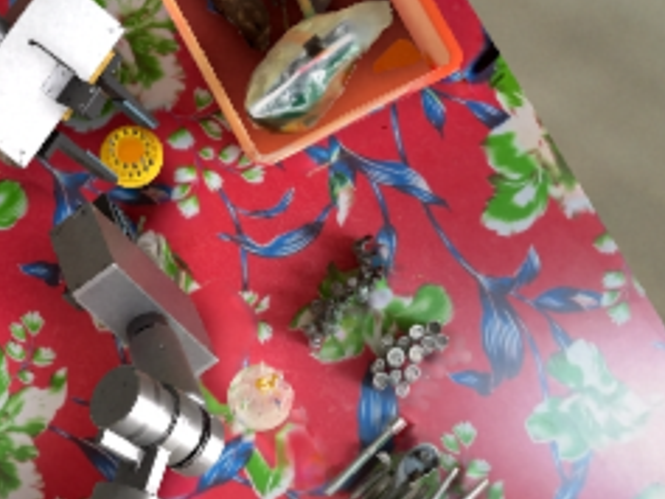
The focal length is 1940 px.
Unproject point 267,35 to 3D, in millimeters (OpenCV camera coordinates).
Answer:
(-57, -191, 1728)

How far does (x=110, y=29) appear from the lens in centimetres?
165.7

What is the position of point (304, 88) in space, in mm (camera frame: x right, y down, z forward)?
(-24, -138, 1671)

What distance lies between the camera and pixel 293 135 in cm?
172.3

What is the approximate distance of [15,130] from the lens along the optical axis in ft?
5.33

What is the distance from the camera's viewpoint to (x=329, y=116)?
1.73 metres

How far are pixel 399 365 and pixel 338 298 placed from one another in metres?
0.08

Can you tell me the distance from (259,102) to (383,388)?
0.871 ft

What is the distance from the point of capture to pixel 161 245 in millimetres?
1700

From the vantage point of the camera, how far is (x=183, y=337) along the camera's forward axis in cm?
157.2

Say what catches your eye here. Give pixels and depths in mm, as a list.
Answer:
- rusty pliers [237,1]: 1728 mm

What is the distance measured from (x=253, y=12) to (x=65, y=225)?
0.29m

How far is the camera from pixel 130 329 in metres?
1.54

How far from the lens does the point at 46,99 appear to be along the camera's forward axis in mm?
1635
